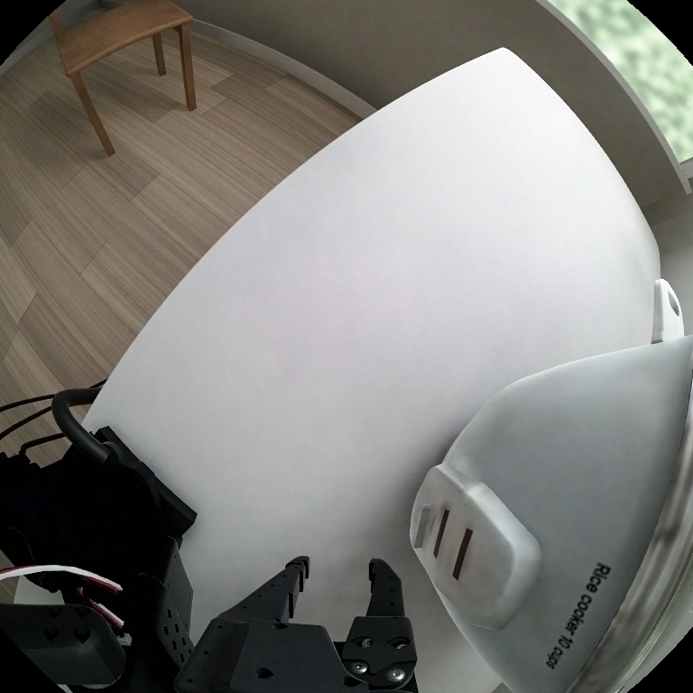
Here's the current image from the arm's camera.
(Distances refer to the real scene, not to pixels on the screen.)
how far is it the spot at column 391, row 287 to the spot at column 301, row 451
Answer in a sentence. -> The straight-line distance between the spot at column 391, row 287 and the spot at column 301, row 451 is 4.9 in.
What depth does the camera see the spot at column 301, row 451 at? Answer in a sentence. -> The spot at column 301, row 451 is at a depth of 7.1 in.
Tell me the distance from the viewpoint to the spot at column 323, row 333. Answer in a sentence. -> The distance from the camera to the spot at column 323, row 333 comes out to 7.5 in.
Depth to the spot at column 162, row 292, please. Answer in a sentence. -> From where the picture was taken, the spot at column 162, row 292 is about 32.0 in away.
